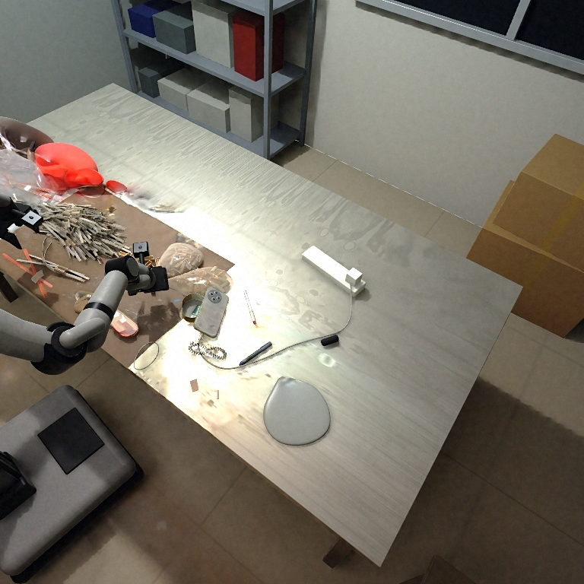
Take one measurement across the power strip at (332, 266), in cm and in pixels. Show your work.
Actual size: about 23.0 cm
Endpoints: (308, 249), (362, 288)
Apparent size = sqrt((362 - 308)^2 + (288 - 249)^2) = 67 px
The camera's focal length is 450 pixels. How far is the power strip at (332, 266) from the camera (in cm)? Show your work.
Distance = focal length * actual size / apparent size = 450 * 23.0 / 67 = 154.5 cm
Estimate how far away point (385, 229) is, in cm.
162.7
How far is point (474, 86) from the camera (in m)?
2.24
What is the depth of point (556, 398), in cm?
203.8
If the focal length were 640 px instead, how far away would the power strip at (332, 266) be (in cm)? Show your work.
Distance = focal length * actual size / apparent size = 640 * 23.0 / 67 = 219.7 cm
